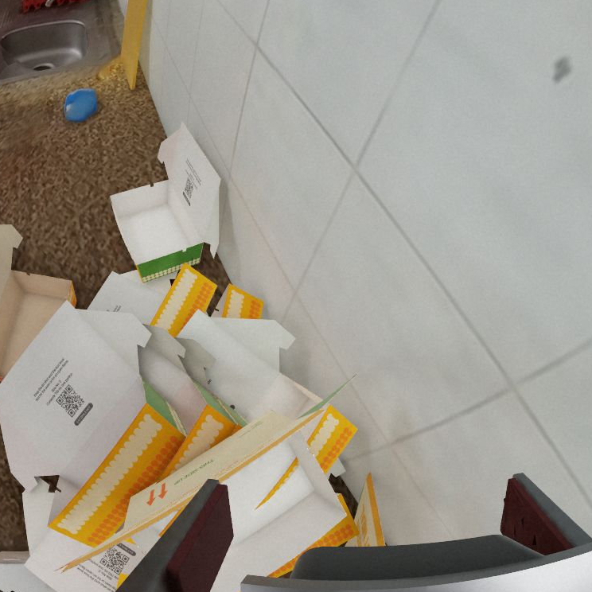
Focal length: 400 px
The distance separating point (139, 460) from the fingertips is 27 cm.
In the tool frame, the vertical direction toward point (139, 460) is down.
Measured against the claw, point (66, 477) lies left.
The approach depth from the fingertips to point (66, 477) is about 23 cm.
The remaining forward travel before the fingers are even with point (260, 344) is 35 cm.
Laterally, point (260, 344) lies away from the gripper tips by 11 cm left.
